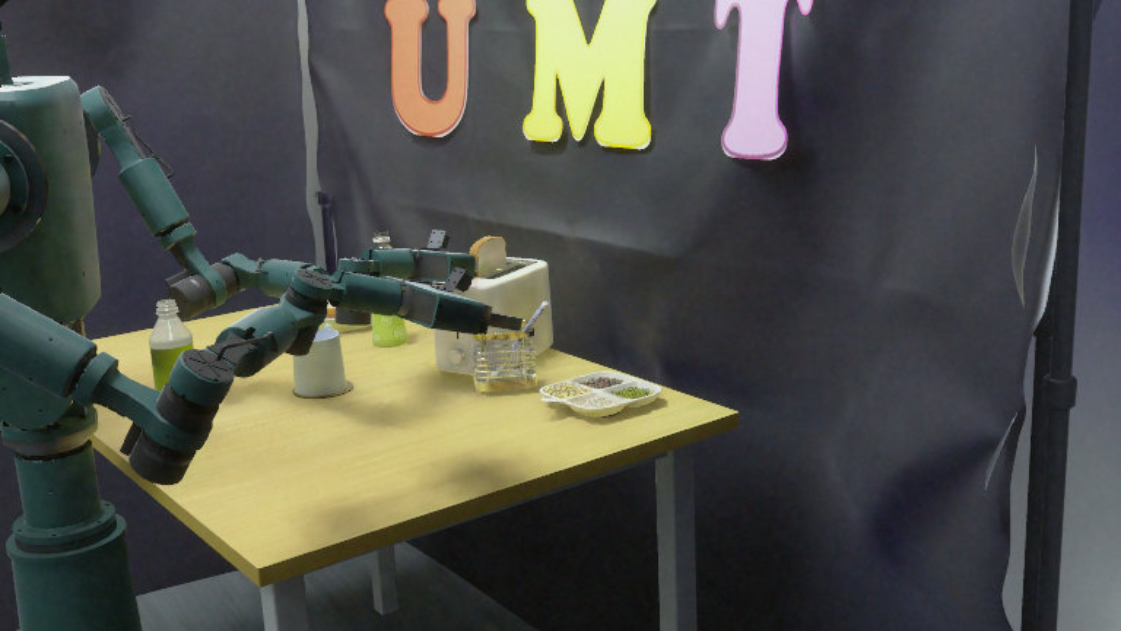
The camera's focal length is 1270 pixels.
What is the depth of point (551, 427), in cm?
189.4
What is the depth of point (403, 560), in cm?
320.1
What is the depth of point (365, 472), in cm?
175.1
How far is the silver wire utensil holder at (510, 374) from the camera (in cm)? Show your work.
Physical size: about 9.5 cm
Edge pixels: (501, 333), (507, 389)
Size in pixels = sqrt((507 - 501)^2 + (389 - 333)^2) = 56 px
Depth = focal length * physical size / size in pixels = 1270 * 9.5 / 56 = 215.4 cm
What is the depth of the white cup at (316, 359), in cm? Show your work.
Physical size: about 8.0 cm
Edge pixels: (293, 363), (342, 356)
Size in pixels = sqrt((342 - 293)^2 + (363 - 356)^2) = 49 px
Depth = focal length * physical size / size in pixels = 1270 * 8.0 / 49 = 207.3 cm
